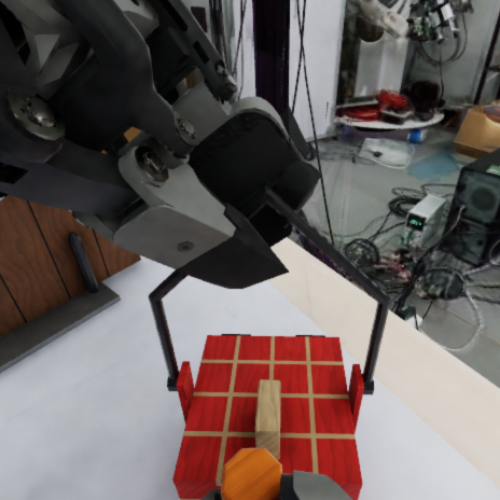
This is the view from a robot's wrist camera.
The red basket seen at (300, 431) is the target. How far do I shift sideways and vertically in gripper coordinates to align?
It's 1.5 cm right and 3.5 cm down.

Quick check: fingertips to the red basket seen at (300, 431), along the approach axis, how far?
4.7 cm forward.

